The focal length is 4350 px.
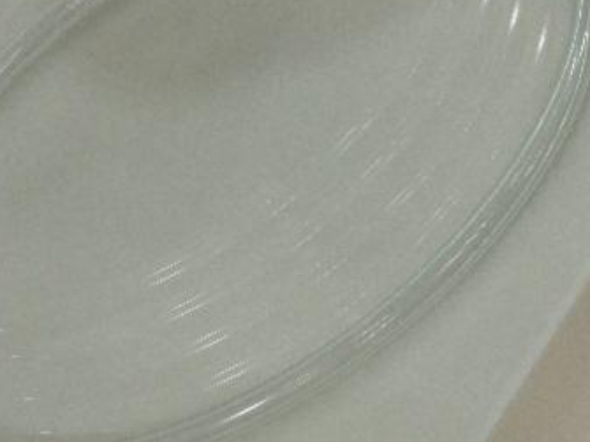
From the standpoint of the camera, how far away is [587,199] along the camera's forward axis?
1.467ft

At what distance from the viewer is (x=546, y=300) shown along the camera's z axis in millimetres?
439

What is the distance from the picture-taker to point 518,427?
0.432m

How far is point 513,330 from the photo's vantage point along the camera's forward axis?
43.8 cm

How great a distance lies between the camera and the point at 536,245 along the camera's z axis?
1.464 feet

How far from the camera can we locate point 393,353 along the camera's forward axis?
17.55 inches

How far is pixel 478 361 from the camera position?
438 mm
